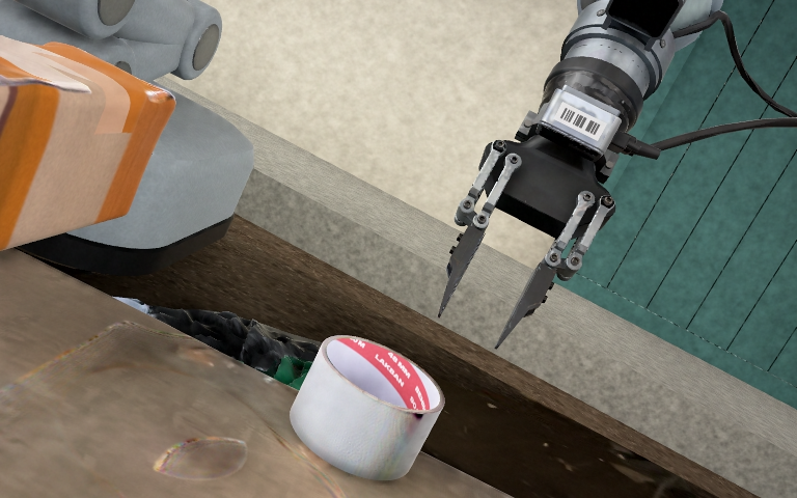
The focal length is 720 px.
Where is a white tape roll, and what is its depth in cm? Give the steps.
Location: (385, 415)
Edges: (305, 379), (426, 439)
Apparent span = √((426 − 305)² + (439 − 379)²) = 135 px
Physical span ≈ 7.7 cm
Distance = focal length × physical span / apparent span = 720 × 7.7 / 135 = 41.1 cm
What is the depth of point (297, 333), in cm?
132.1
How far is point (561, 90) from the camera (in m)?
0.41
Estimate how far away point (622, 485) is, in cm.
138.7
